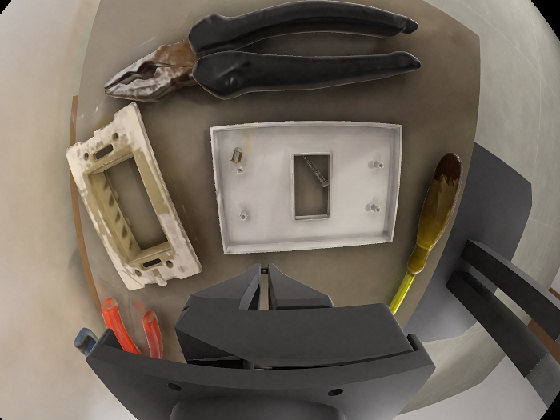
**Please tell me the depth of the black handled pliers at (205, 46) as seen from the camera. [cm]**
10.4 centimetres

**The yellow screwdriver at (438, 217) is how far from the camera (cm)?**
14.2 centimetres

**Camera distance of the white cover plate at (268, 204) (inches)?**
6.0 inches

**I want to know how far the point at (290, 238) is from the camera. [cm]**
16.1 centimetres

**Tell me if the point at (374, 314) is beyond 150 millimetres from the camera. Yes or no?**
no

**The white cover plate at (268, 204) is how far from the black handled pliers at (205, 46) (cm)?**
10.7 centimetres

